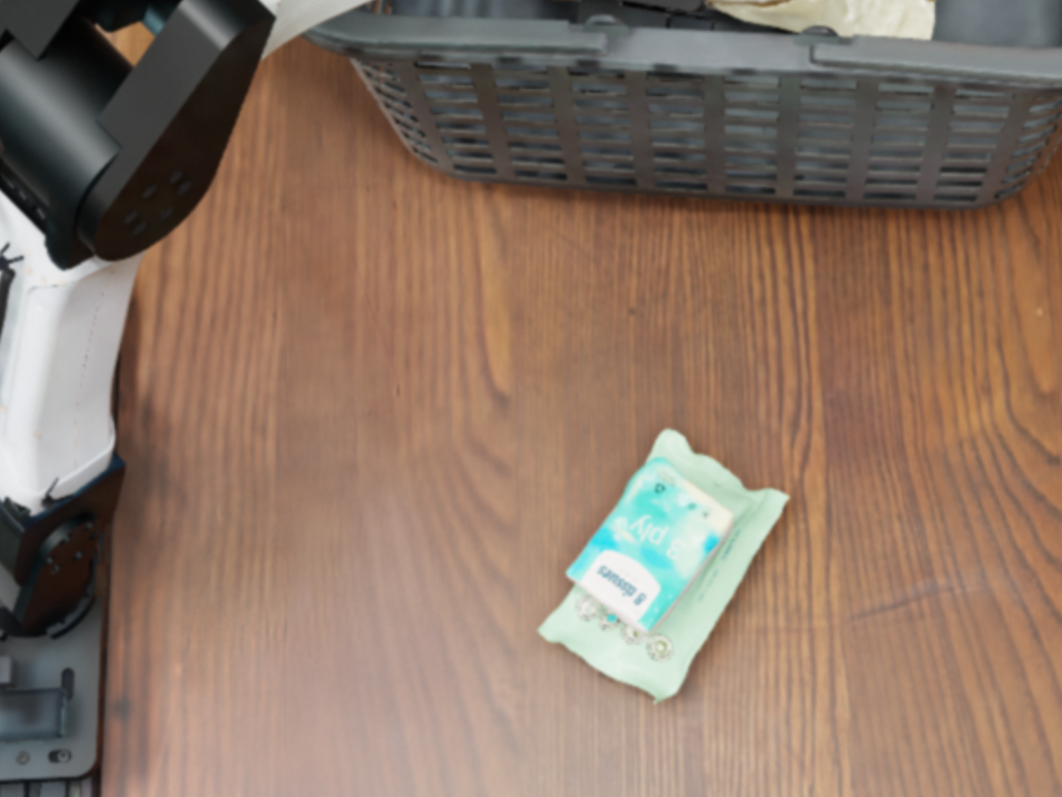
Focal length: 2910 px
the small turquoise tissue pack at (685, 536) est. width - 0.05m
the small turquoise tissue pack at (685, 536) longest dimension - 0.07m
